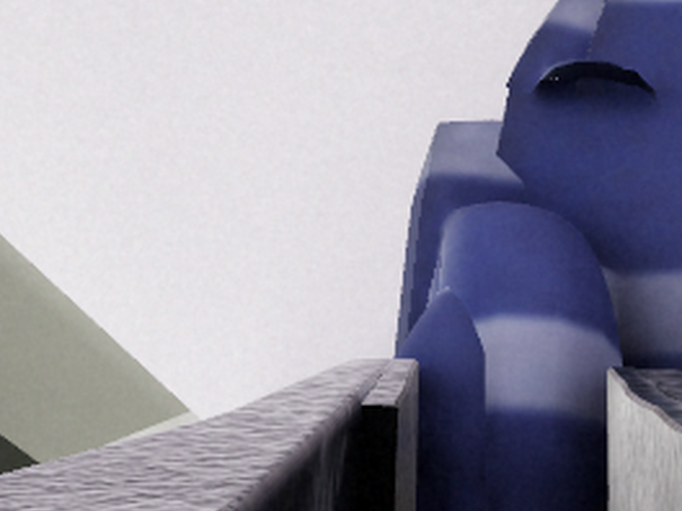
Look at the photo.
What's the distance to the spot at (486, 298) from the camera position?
around 0.107 meters
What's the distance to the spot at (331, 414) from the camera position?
around 0.072 meters
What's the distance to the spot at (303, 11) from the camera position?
around 0.787 meters
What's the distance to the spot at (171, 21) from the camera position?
around 0.773 meters
